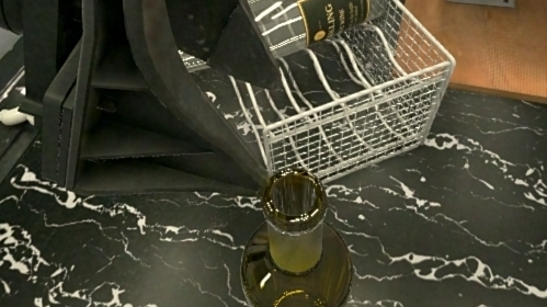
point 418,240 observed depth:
469mm
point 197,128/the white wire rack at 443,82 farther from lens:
the white wire rack at 443,82
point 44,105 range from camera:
121mm
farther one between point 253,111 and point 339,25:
point 253,111
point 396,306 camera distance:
436mm
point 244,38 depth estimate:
207mm
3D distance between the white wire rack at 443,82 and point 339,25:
125mm
